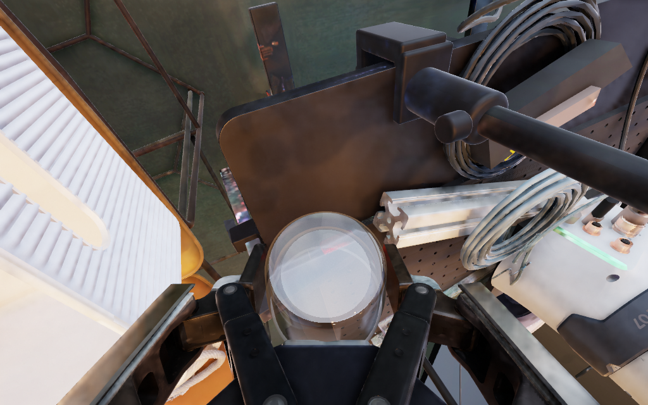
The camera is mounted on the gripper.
### Is the tan chair at pixel <85, 109> or the clear tumbler at pixel <341, 266> the nearer one?
clear tumbler

### How much distance separates the camera from the spot at pixel <56, 116> (centimetres)? Leave out the unit.
17.8

### Please determine how far apart the grey cable coil at pixel <505, 209> and the tan chair at pixel <85, 109> are. Answer in centimetres. Leave out the unit.
37.5

### The spot at pixel <9, 71> or the grey cable coil at pixel <505, 209>, which one's closer?
spot at pixel <9, 71>

### Camera-to-spot at pixel <525, 76> range (centimetres)? Leave out the unit.
26.5

### distance the clear tumbler at pixel <341, 266> and the spot at pixel <269, 142>
Answer in centimetres. Leave out the unit.
11.2

### I'm trying to figure out if the spot at pixel <588, 87> or the spot at pixel <269, 142> is closer to the camera. Which?
spot at pixel <269, 142>

